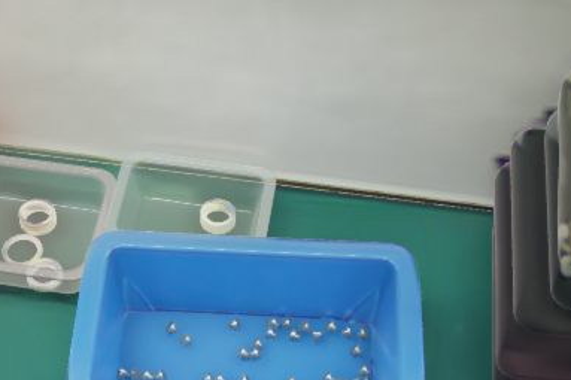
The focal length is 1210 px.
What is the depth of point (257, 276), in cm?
56.6
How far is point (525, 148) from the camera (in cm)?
56.0
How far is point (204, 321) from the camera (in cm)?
58.5
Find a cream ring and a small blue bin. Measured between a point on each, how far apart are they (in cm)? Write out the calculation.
Cream ring: pixel (219, 228), depth ≈ 61.5 cm
Small blue bin: pixel (242, 286), depth ≈ 57.2 cm
Difference in the image plane ≈ 3.0 cm
Depth difference = 61.5 − 57.2 = 4.3 cm
Straight-line distance = √(difference in the image plane² + depth difference²) = √(3.0² + 4.3²) = 5.2 cm
